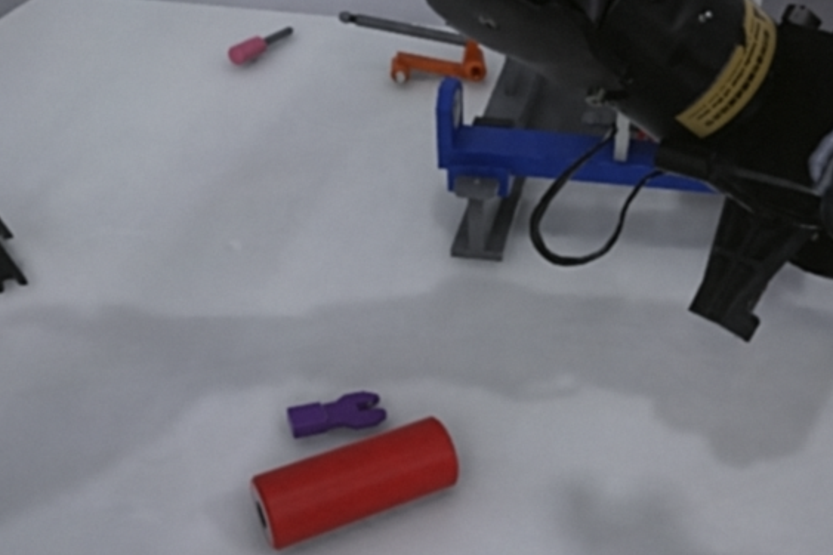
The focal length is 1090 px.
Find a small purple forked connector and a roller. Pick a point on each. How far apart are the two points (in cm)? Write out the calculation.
Small purple forked connector: pixel (315, 416), depth ≈ 46.9 cm
Roller: pixel (392, 472), depth ≈ 42.0 cm
Gap in the image plane ≈ 4.4 cm
Depth gap = 46.9 - 42.0 = 4.9 cm
Distance = sqrt(gap in the image plane^2 + depth gap^2) = sqrt(4.4^2 + 4.9^2) = 6.6 cm
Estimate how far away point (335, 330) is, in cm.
53.2
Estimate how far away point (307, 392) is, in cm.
49.4
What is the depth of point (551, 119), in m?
0.709
